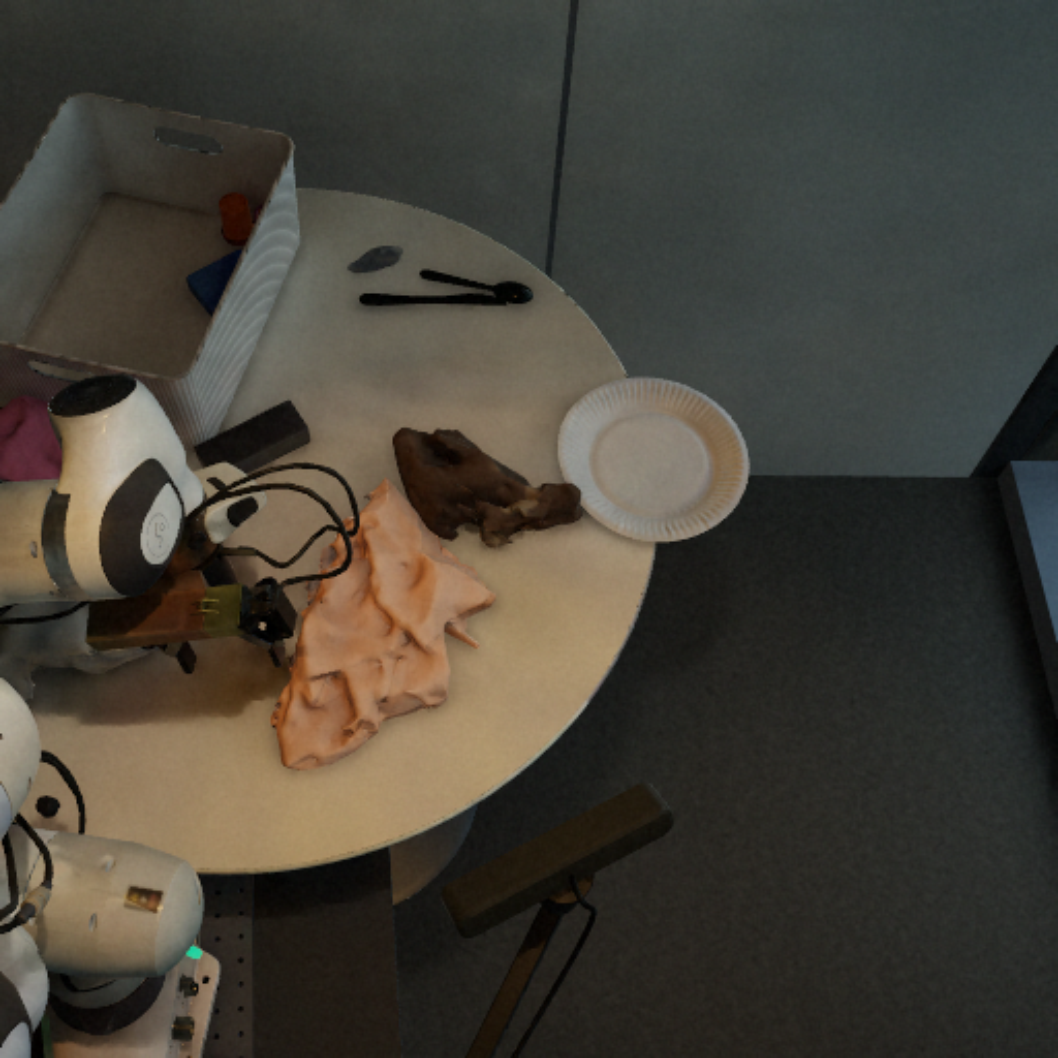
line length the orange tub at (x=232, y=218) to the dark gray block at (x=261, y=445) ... 0.33 metres
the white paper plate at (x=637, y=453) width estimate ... 0.23 metres
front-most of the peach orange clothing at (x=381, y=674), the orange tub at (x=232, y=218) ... the peach orange clothing
